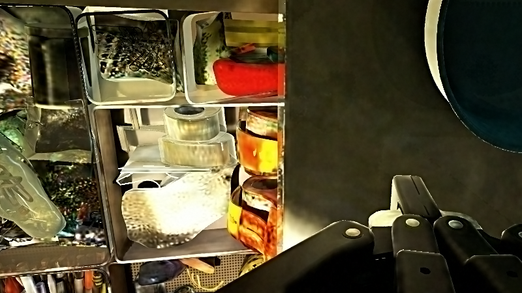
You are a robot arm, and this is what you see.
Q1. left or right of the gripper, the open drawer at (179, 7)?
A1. Left.

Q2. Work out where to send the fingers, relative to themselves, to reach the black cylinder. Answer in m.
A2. 0.238m left, then 0.043m up, then 0.161m forward.

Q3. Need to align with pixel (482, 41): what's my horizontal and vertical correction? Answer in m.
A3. 0.049m right, then 0.057m up.

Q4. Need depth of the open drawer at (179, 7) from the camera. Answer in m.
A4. 0.244m.

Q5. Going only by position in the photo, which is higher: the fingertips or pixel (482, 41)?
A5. Pixel (482, 41).

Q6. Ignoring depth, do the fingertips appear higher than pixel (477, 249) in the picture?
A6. Yes.

